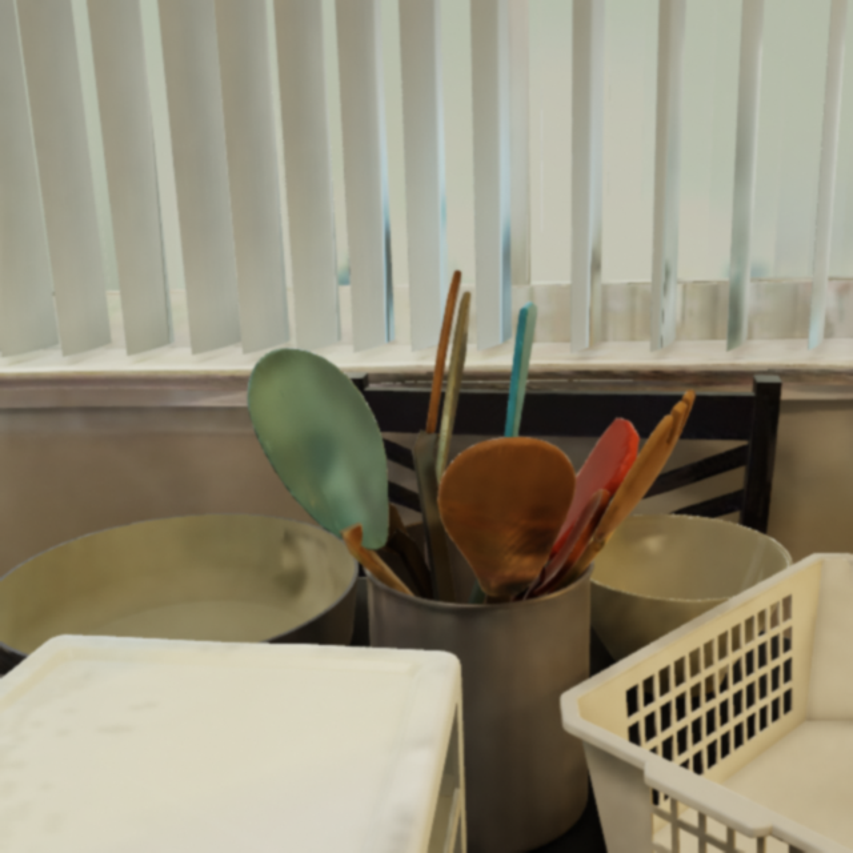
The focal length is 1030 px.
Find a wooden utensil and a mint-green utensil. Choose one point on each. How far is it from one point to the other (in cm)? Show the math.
Wooden utensil: at (491, 500), depth ≈ 45.6 cm
Mint-green utensil: at (313, 441), depth ≈ 56.0 cm
Difference in the image plane ≈ 9.3 cm
Depth difference = 56.0 − 45.6 = 10.4 cm
Straight-line distance = √(difference in the image plane² + depth difference²) = √(9.3² + 10.4²) = 14.0 cm
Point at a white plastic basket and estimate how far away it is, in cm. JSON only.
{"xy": [808, 769], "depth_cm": 62.5}
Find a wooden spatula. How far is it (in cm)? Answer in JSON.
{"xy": [437, 551], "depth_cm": 60.7}
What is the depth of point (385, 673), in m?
0.432
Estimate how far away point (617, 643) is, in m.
0.702
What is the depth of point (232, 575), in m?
0.902
